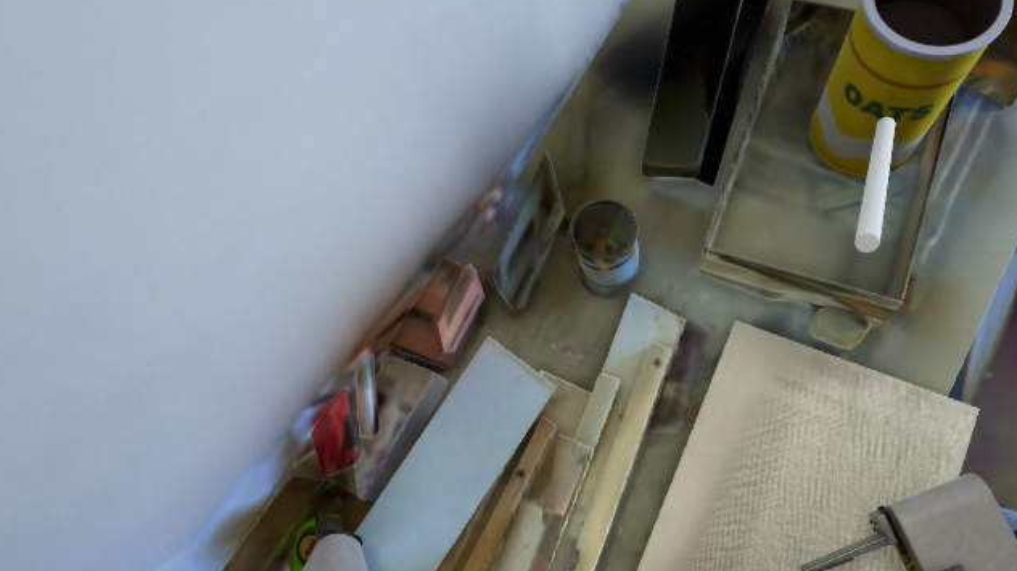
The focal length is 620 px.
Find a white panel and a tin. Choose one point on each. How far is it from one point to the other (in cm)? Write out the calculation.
White panel: at (499, 388), depth: about 68.1 cm
Tin: at (613, 253), depth: about 69.0 cm
Difference across the image: about 19.5 cm
Depth difference = 69.0 - 68.1 = 0.9 cm
Total distance = sqrt(difference across the image^2 + depth difference^2) = sqrt(19.5^2 + 0.9^2) = 19.5 cm
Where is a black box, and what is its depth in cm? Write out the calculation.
Pixel: (699, 79)
Opposite edges: (661, 69), (722, 82)
Size in the image = sqrt((722 - 661)^2 + (82 - 69)^2) = 62 px
Physical size: about 8.0 cm
Distance = focal length * physical size / size in the image = 620 * 8.0 / 62 = 80.0 cm
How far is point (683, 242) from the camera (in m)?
0.77
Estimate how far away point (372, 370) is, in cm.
70.8
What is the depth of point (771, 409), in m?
0.69
